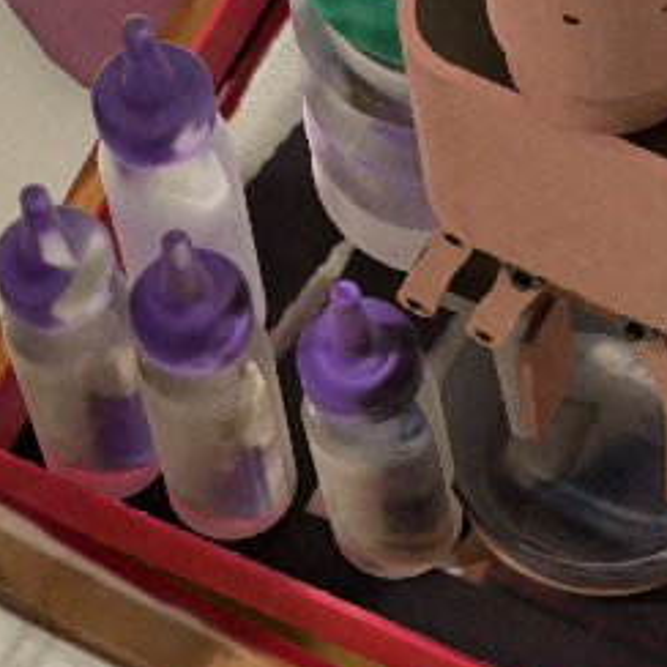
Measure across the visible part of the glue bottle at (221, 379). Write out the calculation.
Real size ~ 3.7 cm
Edges: (142, 399), (275, 366)
Apparent size = sqrt((275 - 142)**2 + (399 - 366)**2) = 137 px
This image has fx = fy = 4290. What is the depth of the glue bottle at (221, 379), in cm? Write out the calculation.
Distance = focal length * real size / apparent size = 4290 * 3.7 / 137 = 115.9 cm
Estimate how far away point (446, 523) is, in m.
1.22
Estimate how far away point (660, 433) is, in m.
1.21
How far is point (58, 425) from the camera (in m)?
1.21
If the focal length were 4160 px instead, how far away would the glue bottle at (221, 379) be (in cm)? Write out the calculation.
Distance = focal length * real size / apparent size = 4160 * 3.7 / 137 = 112.4 cm
